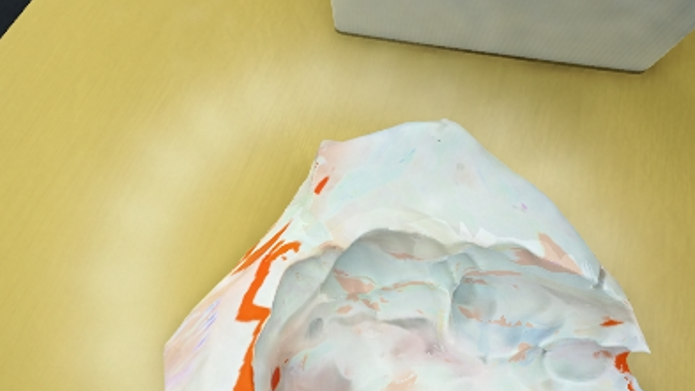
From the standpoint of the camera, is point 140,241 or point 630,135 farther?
point 630,135

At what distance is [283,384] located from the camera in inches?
11.68

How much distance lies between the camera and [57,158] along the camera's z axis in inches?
16.69

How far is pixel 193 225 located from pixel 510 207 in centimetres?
30.0

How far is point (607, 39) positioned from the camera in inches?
17.12

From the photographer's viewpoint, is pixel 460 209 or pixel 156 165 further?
pixel 156 165

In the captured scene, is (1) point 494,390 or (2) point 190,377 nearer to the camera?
(2) point 190,377

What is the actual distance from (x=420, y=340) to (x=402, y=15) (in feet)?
1.143

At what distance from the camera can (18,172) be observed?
41.5 cm

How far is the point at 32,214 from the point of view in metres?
0.394

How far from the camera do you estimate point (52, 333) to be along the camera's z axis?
345 millimetres

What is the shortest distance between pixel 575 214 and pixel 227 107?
0.390 meters

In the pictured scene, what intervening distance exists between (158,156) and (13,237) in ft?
0.618

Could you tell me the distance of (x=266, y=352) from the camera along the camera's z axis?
0.262m

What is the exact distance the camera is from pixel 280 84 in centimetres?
46.9

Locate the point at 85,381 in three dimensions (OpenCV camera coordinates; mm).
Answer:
(-252, 178, 330)

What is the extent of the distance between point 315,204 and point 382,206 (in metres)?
0.045

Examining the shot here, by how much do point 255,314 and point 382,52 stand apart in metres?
0.365

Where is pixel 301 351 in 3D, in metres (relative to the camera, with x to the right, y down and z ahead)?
(-0.042, 0.126, 0.310)

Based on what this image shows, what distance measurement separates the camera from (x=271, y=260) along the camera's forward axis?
10.77 inches

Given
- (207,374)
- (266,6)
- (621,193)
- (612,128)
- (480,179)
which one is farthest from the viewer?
(266,6)

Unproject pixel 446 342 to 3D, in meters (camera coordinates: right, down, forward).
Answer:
(0.073, 0.116, 0.322)

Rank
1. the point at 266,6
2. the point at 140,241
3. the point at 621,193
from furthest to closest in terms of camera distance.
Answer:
the point at 266,6, the point at 621,193, the point at 140,241
